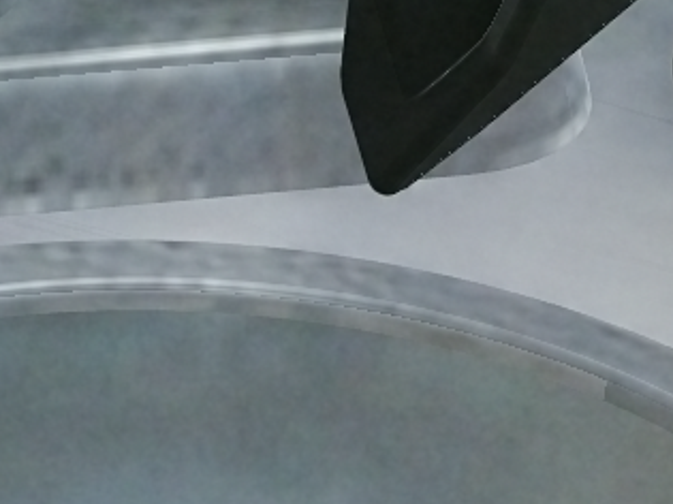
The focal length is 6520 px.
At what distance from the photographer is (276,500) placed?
0.671 metres

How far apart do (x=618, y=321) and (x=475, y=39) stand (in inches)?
4.39

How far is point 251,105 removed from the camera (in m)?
0.684

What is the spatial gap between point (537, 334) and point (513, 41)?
0.113m

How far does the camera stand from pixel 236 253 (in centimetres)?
67.1

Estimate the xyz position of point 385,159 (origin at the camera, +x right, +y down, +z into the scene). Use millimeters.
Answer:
(4, -8, 578)

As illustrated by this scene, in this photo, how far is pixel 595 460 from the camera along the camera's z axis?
0.660 metres

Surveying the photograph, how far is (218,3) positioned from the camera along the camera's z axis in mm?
691

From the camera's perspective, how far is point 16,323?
0.663m

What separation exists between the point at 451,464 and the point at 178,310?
3.2 cm

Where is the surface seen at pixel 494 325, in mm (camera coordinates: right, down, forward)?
(16, 7, 663)

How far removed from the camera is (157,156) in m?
0.682

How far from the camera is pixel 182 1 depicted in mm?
690

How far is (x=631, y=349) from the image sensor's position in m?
0.661

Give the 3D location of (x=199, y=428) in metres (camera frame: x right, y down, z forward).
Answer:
(-0.014, 0.018, 0.670)
